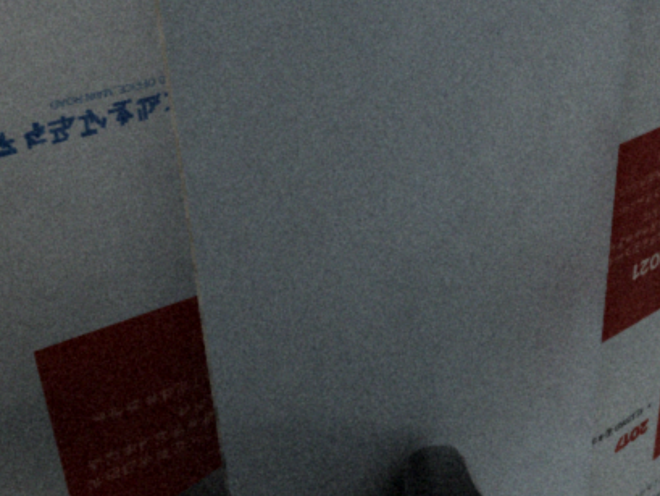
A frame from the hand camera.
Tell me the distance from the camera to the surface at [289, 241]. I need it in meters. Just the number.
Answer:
0.086
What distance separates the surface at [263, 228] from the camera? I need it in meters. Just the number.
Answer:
0.082
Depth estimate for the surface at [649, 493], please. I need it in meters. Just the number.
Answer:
0.262
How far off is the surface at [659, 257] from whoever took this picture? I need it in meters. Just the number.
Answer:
0.218
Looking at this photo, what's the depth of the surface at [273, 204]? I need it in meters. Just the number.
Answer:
0.083
